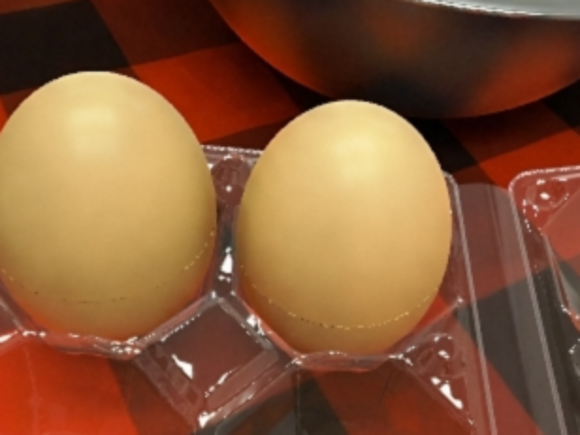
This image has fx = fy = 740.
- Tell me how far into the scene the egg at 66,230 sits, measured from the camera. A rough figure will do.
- 13 centimeters
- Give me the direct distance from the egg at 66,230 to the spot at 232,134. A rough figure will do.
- 10 centimeters
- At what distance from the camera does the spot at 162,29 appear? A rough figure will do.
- 25 centimeters
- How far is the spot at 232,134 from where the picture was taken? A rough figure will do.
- 22 centimeters
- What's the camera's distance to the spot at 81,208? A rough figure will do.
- 13 centimeters
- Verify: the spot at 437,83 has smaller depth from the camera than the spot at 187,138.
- no
